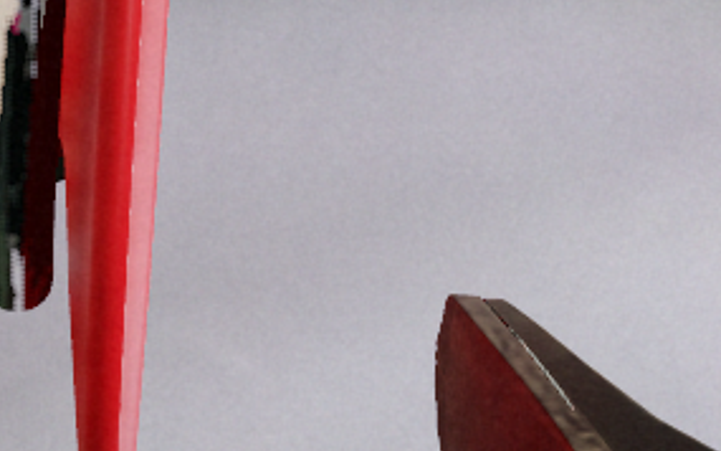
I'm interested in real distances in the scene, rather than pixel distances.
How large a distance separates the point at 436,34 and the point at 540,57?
4.9 centimetres

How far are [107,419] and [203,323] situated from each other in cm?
50.2

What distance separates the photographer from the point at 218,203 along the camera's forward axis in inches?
24.62

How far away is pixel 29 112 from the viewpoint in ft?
0.25

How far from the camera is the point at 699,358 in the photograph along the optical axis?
23.02 inches

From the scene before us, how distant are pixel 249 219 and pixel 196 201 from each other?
0.079 feet

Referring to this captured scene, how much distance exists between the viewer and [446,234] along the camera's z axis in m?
0.62

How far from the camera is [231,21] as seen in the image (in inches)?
28.15

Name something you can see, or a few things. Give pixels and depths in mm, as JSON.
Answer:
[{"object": "red wine glass", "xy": [122, 16], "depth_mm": 72}]

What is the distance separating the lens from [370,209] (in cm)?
63.0

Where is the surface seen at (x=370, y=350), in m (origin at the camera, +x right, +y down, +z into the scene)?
(0.003, 0.046, 0.575)

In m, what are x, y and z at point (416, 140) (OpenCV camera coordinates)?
(0.024, -0.037, 0.662)

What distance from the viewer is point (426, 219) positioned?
62.8cm

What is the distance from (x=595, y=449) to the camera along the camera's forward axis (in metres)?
0.11
